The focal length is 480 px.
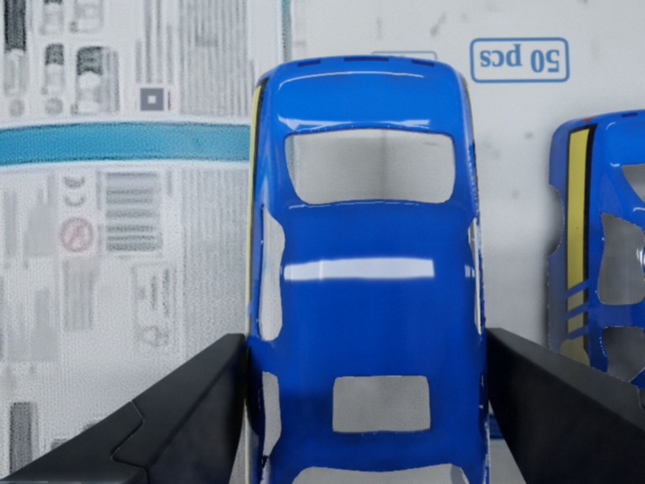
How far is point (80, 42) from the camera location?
0.155 meters

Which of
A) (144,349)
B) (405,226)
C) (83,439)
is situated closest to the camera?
(83,439)

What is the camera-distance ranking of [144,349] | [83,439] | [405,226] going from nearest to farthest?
[83,439] < [405,226] < [144,349]

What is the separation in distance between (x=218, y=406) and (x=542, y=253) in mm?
124

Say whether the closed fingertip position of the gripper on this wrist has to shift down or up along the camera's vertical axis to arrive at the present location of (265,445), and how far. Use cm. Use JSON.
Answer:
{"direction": "down", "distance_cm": 4.0}

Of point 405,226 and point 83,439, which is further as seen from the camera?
point 405,226

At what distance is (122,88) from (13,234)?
58mm

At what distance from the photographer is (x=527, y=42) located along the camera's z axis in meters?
0.164

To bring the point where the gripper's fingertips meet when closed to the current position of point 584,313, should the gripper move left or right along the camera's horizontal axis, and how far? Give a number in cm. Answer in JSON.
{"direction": "right", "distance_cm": 6.9}

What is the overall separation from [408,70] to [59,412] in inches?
5.72

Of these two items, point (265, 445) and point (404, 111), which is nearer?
point (404, 111)

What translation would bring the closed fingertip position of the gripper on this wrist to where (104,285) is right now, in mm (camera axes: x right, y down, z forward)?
(-77, -11, 45)

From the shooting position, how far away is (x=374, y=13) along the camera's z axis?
16.3 cm

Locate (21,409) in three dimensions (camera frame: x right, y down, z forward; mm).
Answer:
(-96, 53, 154)

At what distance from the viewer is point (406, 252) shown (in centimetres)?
8.3

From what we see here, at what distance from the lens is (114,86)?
0.508 feet

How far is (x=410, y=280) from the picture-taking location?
0.272 feet

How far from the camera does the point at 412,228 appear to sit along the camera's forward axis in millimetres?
84

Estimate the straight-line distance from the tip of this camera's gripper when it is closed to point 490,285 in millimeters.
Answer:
73

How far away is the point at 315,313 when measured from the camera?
0.082 meters

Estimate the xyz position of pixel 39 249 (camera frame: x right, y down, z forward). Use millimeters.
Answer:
(-91, 3, 155)

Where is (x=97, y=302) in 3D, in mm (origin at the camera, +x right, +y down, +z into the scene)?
(-71, 19, 154)

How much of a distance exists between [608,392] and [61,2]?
0.181 meters

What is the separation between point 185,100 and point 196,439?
11.5cm

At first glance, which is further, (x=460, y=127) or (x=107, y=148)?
(x=107, y=148)

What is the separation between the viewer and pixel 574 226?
14.5 cm

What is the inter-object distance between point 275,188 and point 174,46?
0.310 ft
